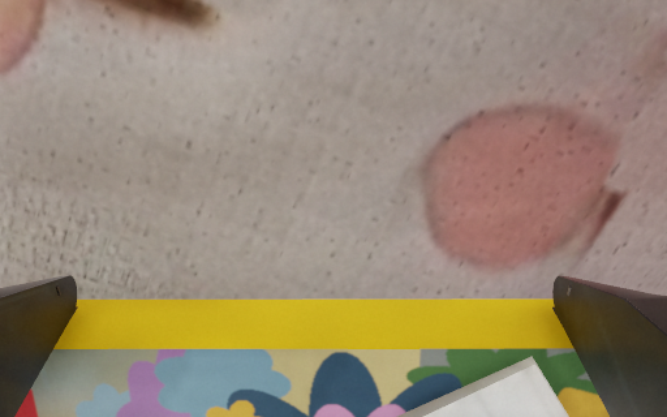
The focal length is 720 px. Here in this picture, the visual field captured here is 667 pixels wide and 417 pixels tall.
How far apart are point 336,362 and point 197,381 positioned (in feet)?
0.088

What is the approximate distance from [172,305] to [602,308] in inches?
3.22

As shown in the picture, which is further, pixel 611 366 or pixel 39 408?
pixel 39 408

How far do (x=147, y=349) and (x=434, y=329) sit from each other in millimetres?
54

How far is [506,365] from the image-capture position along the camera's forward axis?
0.135 meters

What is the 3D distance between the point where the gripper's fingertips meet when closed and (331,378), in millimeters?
25

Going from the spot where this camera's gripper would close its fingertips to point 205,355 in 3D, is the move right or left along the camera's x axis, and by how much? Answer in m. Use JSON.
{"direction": "left", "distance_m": 0.021}

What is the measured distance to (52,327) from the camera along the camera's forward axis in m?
0.131

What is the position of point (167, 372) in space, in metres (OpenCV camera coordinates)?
(-0.031, 0.031, 0.136)

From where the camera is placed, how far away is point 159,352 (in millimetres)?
134

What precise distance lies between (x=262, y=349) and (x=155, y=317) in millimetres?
24

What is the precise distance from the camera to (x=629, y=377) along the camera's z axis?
10.7 centimetres

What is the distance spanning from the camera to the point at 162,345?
0.134 metres

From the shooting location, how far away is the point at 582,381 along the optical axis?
137mm

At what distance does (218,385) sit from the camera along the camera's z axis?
0.137 m

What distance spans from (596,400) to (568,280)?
25mm

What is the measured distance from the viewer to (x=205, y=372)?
136mm

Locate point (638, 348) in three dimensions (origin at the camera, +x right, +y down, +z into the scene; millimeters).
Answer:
(44, 20, 103)

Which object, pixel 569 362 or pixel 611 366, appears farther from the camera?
pixel 569 362

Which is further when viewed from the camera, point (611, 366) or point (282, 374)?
point (282, 374)

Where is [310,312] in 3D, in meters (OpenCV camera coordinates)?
(-0.005, 0.021, 0.144)

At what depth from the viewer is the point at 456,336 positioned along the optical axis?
13.7 cm

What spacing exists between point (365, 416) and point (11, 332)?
2.62 inches

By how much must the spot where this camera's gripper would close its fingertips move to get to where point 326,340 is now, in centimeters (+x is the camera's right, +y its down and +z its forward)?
(0.2, 1.0, -1.8)
